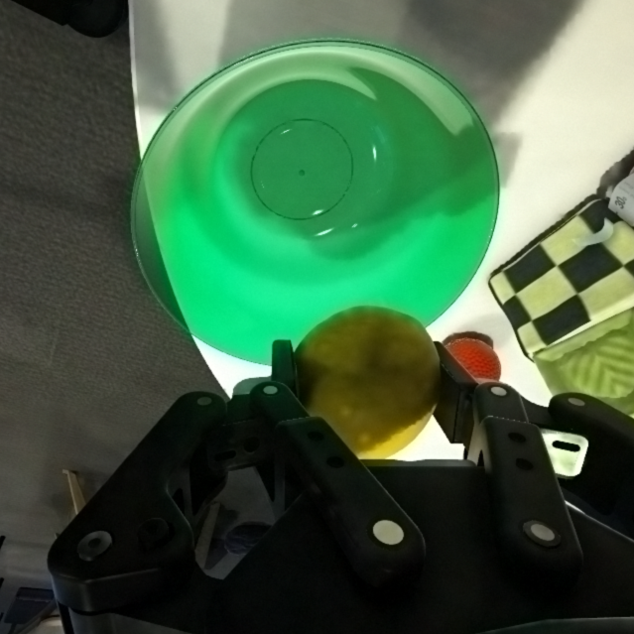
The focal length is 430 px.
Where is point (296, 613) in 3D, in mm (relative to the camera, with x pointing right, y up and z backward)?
(-4, -44, -64)

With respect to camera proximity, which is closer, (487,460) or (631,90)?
(487,460)

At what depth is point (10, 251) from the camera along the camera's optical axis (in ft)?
3.467

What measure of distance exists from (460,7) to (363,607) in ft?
0.782

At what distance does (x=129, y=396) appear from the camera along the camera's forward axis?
4.847 ft

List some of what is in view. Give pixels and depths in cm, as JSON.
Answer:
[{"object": "green bowl", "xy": [315, 165], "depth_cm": 24.1}, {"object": "patterned toy block", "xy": [594, 280], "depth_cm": 24.6}]

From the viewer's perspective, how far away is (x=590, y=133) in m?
0.250

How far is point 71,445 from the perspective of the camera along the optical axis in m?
1.649

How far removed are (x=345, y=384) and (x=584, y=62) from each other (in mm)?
211

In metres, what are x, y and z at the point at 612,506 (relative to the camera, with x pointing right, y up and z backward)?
(0.075, -0.049, -0.119)

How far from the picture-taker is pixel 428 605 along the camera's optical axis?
6.7cm

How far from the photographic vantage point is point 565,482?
126mm

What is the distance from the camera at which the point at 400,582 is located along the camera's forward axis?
0.067 meters

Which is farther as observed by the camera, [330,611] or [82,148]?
[82,148]

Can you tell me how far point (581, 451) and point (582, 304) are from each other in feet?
0.487

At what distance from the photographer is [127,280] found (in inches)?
45.41

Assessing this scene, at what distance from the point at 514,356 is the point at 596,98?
0.642ft

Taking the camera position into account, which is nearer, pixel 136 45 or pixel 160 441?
pixel 160 441
